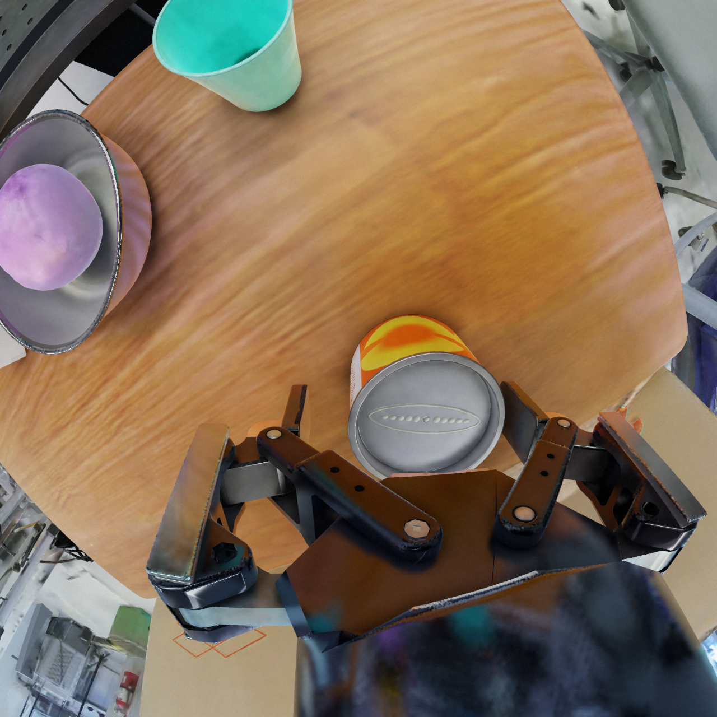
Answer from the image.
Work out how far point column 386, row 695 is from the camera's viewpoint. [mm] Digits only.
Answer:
28
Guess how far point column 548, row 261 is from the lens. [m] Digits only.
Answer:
0.170
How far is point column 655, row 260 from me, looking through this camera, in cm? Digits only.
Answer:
16.7
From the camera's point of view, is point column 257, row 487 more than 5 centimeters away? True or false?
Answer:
True
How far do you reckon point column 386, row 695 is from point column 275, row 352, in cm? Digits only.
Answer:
17.2
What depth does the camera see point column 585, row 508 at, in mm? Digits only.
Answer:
188
